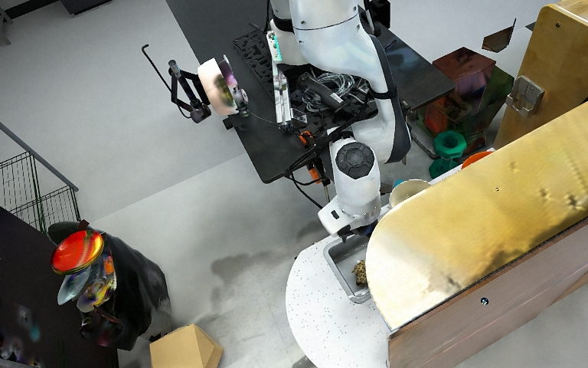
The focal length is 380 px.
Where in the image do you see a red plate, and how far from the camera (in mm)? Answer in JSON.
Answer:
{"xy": [83, 245], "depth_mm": 1102}

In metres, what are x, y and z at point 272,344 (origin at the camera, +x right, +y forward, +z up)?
(-0.083, 1.500, -0.630)

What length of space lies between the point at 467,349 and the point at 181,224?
1.37 metres

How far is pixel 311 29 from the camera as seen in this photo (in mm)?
598

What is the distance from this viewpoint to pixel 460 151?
1.59 m

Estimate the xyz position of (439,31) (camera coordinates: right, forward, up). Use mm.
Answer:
(898, 2364, 941)

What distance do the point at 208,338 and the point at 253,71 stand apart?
988 mm

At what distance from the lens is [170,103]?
248.2 centimetres

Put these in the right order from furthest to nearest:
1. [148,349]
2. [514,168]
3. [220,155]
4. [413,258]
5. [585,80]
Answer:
[220,155] → [148,349] → [585,80] → [514,168] → [413,258]

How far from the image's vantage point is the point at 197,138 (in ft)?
7.37

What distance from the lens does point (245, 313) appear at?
1.59 meters

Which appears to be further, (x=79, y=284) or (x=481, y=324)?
(x=79, y=284)

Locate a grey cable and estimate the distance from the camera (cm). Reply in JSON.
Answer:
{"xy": [323, 77], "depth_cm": 111.9}

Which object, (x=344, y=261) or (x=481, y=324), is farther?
(x=344, y=261)

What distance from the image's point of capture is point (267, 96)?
3.874ft

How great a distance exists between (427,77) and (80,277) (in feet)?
3.63

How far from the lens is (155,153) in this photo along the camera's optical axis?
224.4cm

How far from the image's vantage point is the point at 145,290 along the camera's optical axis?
4.745 ft

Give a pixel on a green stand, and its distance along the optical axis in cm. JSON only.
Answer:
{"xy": [445, 148], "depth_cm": 160.9}

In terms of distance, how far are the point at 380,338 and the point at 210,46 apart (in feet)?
3.69
